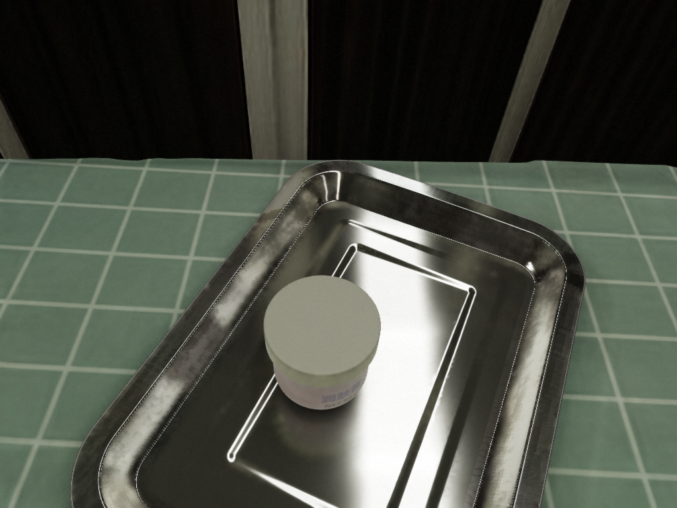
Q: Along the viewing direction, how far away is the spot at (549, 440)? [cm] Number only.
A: 24.3
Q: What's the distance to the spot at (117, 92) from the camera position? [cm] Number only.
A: 64.9
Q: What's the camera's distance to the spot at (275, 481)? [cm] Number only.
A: 24.2
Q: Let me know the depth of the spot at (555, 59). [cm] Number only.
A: 83.3
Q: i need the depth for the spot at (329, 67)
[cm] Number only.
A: 54.5
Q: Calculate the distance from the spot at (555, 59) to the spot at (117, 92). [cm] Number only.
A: 63.9
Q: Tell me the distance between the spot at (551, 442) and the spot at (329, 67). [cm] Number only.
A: 42.2
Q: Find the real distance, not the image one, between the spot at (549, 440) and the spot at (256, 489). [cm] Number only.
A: 13.3
